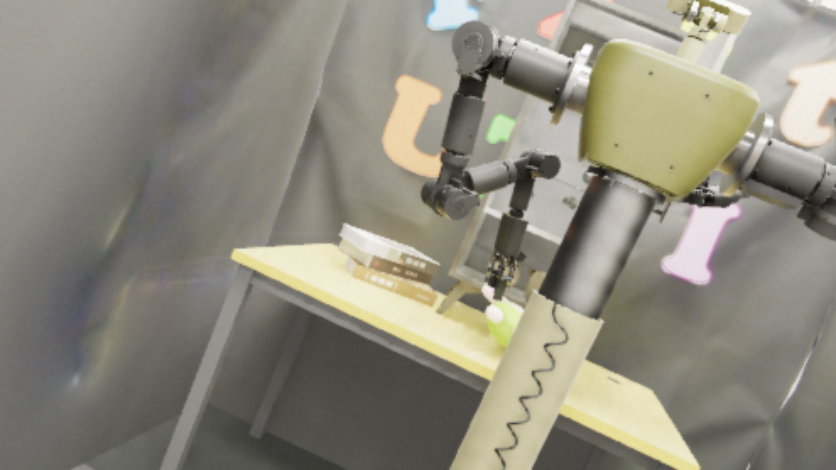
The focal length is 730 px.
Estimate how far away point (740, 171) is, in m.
1.371
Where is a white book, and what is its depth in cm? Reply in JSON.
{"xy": [380, 244], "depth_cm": 207.4}
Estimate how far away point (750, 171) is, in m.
1.361
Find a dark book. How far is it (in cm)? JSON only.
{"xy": [396, 267], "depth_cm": 215.3}
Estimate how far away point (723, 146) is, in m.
1.358
